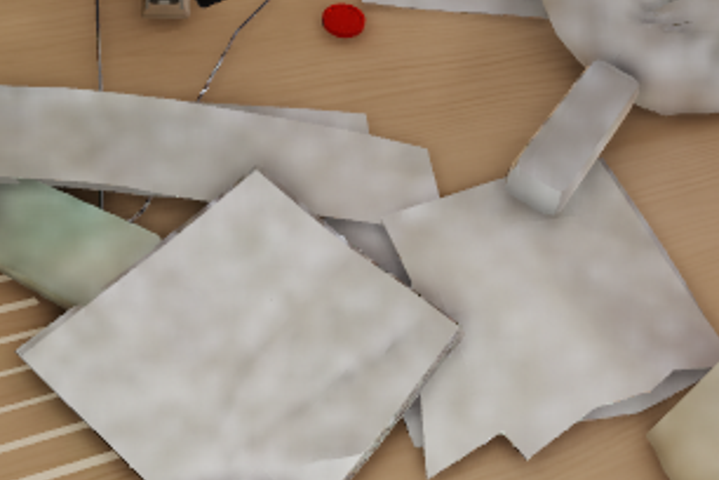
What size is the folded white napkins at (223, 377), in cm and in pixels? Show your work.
Actual size ≈ 16.2 cm
Endpoints: (133, 470), (353, 244)
Apparent size = √((353 − 133)² + (470 − 244)²) = 315 px
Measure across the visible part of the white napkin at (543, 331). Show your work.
Actual size ≈ 15.7 cm
Endpoints: (486, 183), (579, 421)
Apparent size = √((579 − 486)² + (421 − 183)²) = 256 px
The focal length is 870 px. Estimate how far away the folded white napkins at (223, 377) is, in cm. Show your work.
Depth = focal length × actual size ÷ apparent size = 870 × 16.2 ÷ 315 = 44.7 cm
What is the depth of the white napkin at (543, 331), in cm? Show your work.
Depth = focal length × actual size ÷ apparent size = 870 × 15.7 ÷ 256 = 53.4 cm
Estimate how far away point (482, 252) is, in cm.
51.5
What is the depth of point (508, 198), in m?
0.55
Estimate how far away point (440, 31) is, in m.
0.66
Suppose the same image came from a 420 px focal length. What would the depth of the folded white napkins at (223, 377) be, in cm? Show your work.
Depth = focal length × actual size ÷ apparent size = 420 × 16.2 ÷ 315 = 21.6 cm
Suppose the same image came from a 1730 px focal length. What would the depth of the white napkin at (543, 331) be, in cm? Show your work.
Depth = focal length × actual size ÷ apparent size = 1730 × 15.7 ÷ 256 = 106.1 cm
